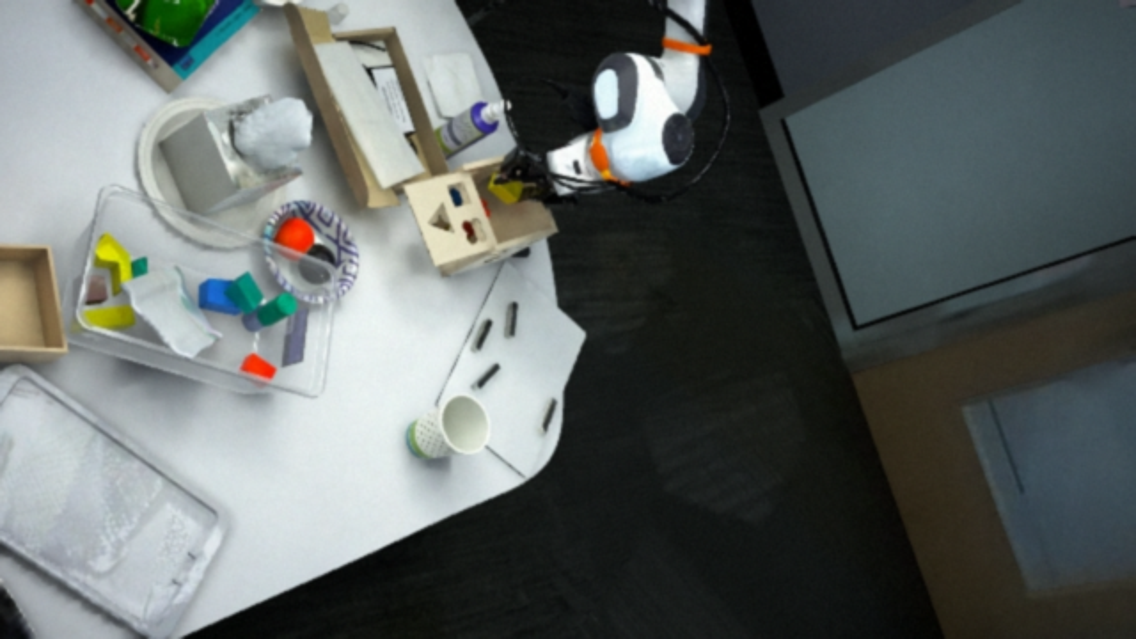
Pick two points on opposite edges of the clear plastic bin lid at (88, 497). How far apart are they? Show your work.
Real size ≈ 19.3 cm
Endpoints: (39, 567), (130, 440)
Size in the image = √((130 - 39)² + (567 - 440)²) = 156 px
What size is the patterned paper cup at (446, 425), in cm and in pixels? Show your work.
Real size ≈ 13.0 cm
Endpoints: (404, 430), (489, 421)
Size in the image = √((489 - 404)² + (430 - 421)²) = 85 px
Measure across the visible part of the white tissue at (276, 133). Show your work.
Real size ≈ 7.7 cm
Endpoints: (256, 110), (296, 155)
Size in the image = √((296 - 256)² + (155 - 110)²) = 60 px
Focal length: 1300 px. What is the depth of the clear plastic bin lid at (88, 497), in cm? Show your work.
Distance = focal length · real size / size in the image = 1300 · 19.3 / 156 = 160.8 cm
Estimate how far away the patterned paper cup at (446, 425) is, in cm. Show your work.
Distance = focal length · real size / size in the image = 1300 · 13.0 / 85 = 198.8 cm
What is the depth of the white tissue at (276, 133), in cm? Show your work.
Distance = focal length · real size / size in the image = 1300 · 7.7 / 60 = 166.8 cm
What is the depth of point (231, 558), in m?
1.695
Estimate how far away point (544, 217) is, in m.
2.056
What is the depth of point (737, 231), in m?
3.877
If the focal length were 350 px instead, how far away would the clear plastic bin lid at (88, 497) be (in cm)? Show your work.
Distance = focal length · real size / size in the image = 350 · 19.3 / 156 = 43.3 cm
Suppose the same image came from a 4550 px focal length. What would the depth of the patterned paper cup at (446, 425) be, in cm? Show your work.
Distance = focal length · real size / size in the image = 4550 · 13.0 / 85 = 695.9 cm
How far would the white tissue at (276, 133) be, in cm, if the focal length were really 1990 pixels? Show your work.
Distance = focal length · real size / size in the image = 1990 · 7.7 / 60 = 255.4 cm
